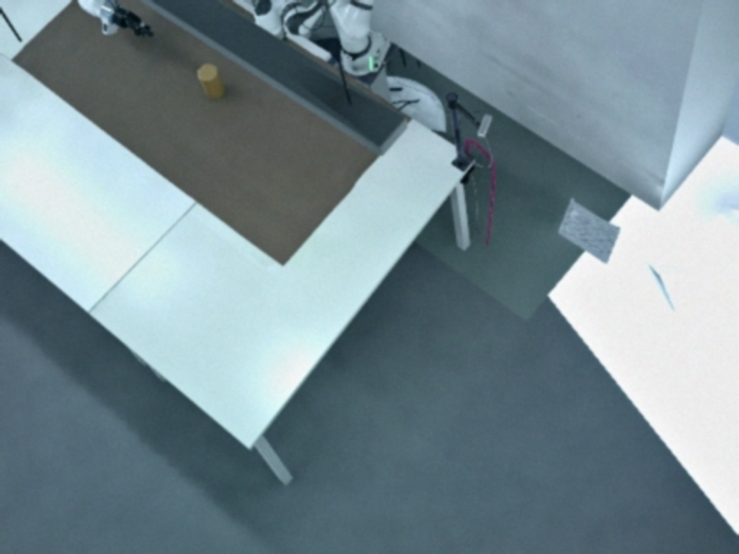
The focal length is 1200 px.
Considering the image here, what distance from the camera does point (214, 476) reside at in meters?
5.058

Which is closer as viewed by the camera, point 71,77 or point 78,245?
point 78,245

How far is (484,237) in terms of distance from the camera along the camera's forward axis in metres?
5.359

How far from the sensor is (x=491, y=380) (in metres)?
5.079

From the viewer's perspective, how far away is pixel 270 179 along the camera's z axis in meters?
4.750

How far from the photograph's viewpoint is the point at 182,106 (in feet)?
16.246

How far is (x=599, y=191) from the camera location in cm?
538.1

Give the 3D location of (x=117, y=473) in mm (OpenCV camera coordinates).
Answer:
(-1071, 838, 5118)

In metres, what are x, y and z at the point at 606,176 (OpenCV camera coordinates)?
(1.063, -0.449, 5.386)

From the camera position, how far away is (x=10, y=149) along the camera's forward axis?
497.0 cm

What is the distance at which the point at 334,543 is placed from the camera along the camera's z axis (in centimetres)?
487.6

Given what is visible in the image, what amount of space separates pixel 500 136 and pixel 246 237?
1494mm

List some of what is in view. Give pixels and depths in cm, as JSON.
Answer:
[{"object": "brown bamboo cup", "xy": [210, 87], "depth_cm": 486.9}]

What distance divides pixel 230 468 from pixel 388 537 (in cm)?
73.9

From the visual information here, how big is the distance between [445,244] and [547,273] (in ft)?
1.554

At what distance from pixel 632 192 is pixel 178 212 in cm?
201.3

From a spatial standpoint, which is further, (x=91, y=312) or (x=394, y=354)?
(x=394, y=354)
